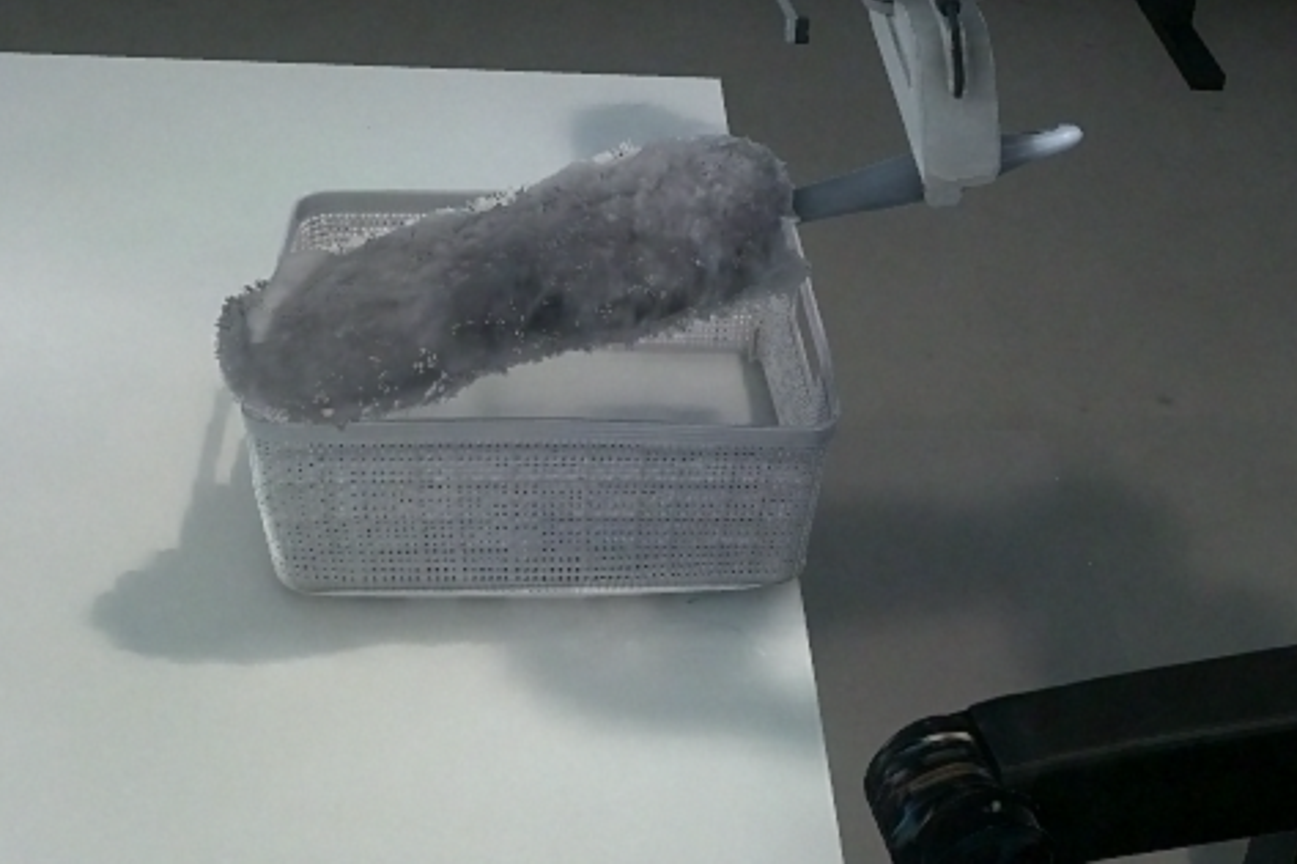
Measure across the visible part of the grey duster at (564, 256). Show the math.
Actual size ≈ 8.7 cm
Opposite edges: (539, 181), (594, 345)
Apparent size = √((594 - 539)² + (345 - 181)²) = 173 px
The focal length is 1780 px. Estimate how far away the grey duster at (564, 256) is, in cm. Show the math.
Depth = focal length · actual size / apparent size = 1780 · 8.7 / 173 = 89.5 cm
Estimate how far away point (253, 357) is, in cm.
86.6
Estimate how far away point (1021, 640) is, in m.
2.211
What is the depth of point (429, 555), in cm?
104.0
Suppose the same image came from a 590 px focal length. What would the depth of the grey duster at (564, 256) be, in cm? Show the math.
Depth = focal length · actual size / apparent size = 590 · 8.7 / 173 = 29.7 cm
